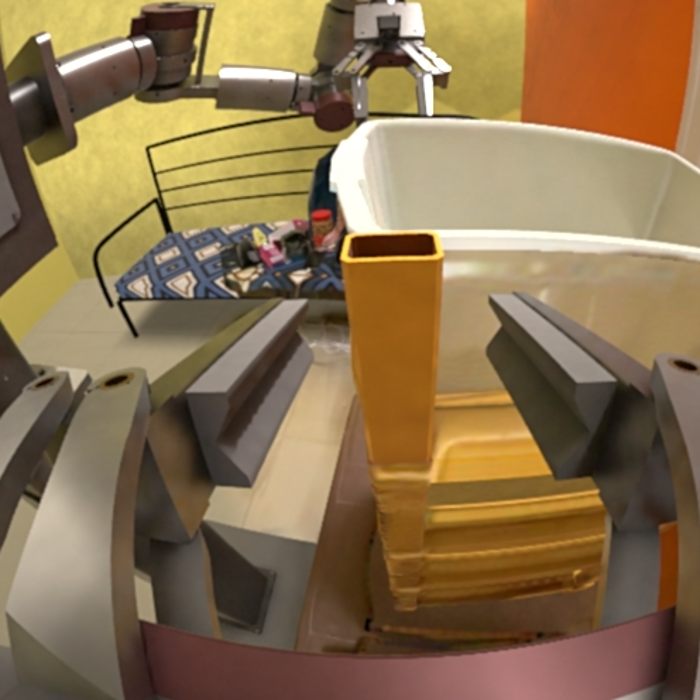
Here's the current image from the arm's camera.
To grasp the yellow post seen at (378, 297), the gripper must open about 1.3 in.
